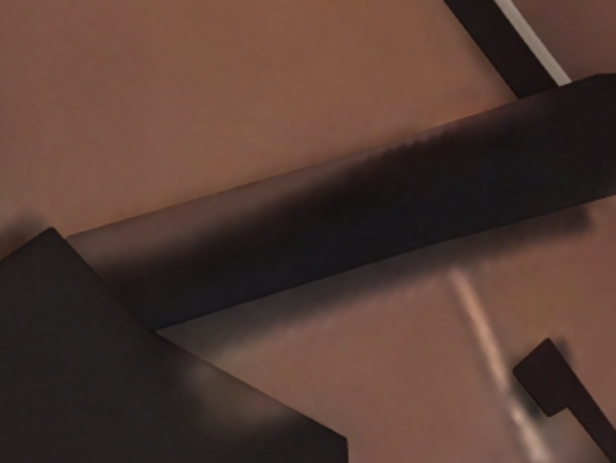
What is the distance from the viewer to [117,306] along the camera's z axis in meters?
0.533

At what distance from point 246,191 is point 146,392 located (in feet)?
0.190

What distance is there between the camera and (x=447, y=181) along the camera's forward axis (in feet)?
1.964

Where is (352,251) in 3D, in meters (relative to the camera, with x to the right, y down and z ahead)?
(0.010, 0.005, 0.577)

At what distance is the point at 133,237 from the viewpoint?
0.543 m

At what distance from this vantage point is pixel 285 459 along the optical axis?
54.9cm

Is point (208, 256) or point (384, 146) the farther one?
point (384, 146)

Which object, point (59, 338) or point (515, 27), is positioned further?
point (515, 27)

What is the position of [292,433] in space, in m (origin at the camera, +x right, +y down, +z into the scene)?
(-0.004, 0.045, 0.551)

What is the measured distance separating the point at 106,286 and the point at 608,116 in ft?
0.539

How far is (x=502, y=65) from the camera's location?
2.042ft

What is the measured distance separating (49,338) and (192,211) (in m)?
0.051

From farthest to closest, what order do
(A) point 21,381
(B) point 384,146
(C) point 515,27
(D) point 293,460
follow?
(C) point 515,27 → (B) point 384,146 → (D) point 293,460 → (A) point 21,381

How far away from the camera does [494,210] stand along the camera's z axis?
0.605m

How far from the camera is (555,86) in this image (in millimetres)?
631

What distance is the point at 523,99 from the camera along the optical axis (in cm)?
62.1

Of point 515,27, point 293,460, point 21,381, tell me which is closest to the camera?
point 21,381

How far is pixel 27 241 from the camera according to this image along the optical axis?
52.5cm

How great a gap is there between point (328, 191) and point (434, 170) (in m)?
0.033

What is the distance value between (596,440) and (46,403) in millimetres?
159

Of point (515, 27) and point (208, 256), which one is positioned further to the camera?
point (515, 27)

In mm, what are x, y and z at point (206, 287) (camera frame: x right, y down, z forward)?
(-23, 13, 551)

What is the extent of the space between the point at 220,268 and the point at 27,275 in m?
0.051
